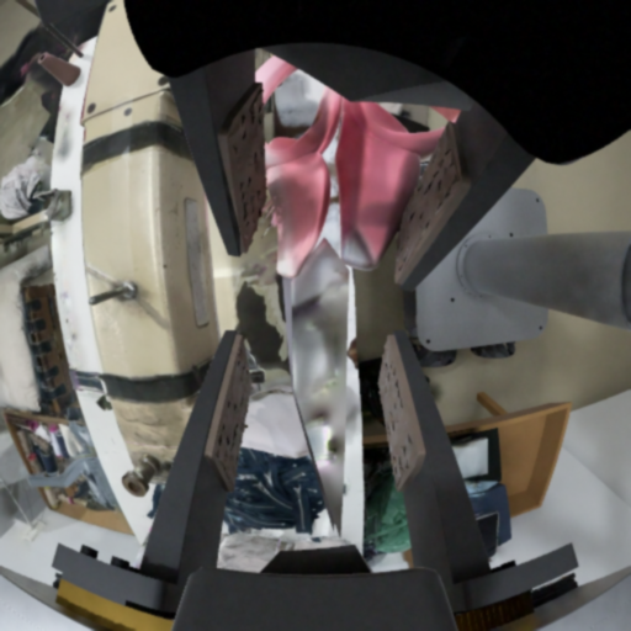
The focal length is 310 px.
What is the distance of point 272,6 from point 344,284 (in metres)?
0.089

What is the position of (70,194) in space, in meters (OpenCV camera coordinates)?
(-0.394, -0.196, 0.370)

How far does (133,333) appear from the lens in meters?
0.184

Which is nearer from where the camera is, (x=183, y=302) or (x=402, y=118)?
(x=183, y=302)

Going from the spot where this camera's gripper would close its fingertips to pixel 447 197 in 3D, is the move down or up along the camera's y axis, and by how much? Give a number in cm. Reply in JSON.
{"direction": "up", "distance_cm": 4.1}

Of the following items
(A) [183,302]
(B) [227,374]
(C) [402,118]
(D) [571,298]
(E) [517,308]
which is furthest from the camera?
(C) [402,118]

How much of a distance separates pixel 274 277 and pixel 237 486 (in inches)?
12.59

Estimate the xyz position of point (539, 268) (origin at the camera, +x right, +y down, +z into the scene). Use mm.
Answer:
(415, -88, 474)

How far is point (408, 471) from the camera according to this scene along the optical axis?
0.235 feet

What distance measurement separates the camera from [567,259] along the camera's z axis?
15.56 inches

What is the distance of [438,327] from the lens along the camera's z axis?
86.0cm

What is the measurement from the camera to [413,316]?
994 mm

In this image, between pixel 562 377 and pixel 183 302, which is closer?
pixel 183 302

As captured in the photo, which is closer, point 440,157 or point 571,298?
point 440,157

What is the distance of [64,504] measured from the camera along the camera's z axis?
2.606ft

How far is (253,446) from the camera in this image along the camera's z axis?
0.377m

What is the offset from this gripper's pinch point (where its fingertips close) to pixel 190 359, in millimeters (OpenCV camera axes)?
(-87, 15, 96)

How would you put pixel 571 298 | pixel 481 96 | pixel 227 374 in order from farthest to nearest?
1. pixel 571 298
2. pixel 227 374
3. pixel 481 96

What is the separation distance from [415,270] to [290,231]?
0.136ft

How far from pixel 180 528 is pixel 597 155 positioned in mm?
1967

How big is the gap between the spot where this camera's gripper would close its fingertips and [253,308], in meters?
0.307

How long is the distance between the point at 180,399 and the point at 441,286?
0.798 m

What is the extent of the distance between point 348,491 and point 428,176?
500mm

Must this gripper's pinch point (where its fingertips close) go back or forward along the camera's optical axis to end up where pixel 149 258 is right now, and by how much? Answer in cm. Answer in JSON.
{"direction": "forward", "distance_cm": 7.0}

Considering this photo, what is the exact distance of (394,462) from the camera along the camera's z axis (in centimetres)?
8.4

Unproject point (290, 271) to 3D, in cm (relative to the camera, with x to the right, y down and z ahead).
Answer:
(-0.8, -1.4, 9.9)

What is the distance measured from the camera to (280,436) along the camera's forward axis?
1.185 feet
